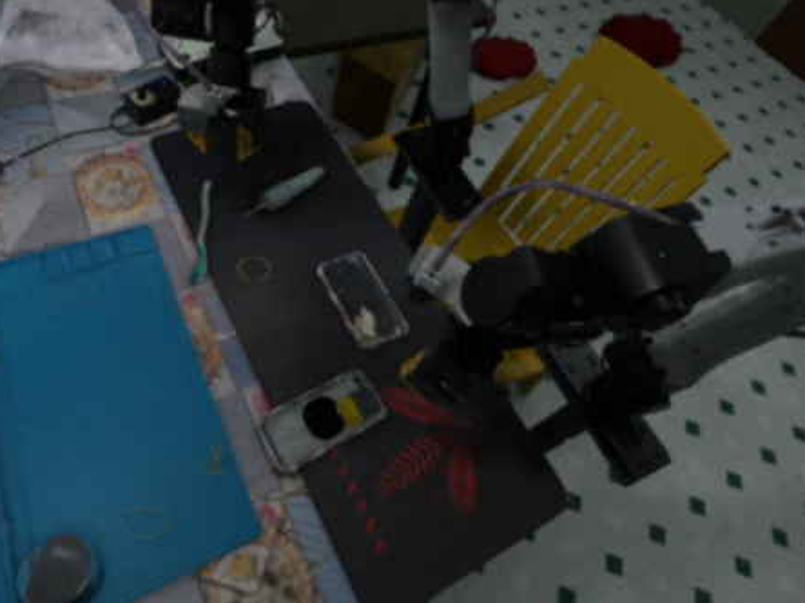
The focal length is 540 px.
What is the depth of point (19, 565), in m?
0.557
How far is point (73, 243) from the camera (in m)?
0.774
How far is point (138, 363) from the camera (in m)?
0.695
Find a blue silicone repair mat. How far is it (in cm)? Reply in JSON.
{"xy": [69, 379], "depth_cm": 67.0}
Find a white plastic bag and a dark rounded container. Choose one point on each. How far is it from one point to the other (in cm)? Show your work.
White plastic bag: at (78, 24), depth ≈ 93.4 cm
Dark rounded container: at (58, 574), depth ≈ 53.8 cm
Gap in the image plane ≈ 74.8 cm
Depth gap = 93.4 - 53.8 = 39.6 cm
Straight-line distance = √(gap in the image plane² + depth gap²) = √(74.8² + 39.6²) = 84.6 cm
